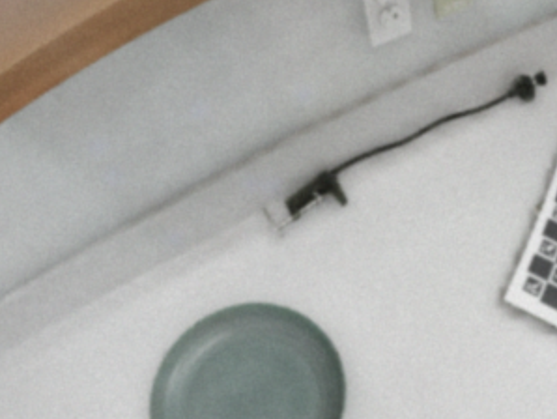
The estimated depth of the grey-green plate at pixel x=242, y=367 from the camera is 0.61 m.
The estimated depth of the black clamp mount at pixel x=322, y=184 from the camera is 0.73 m.
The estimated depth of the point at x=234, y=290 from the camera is 0.69 m.
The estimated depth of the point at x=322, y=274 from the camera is 0.67 m.
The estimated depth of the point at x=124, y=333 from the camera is 0.69 m.
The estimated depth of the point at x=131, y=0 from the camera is 0.16 m.
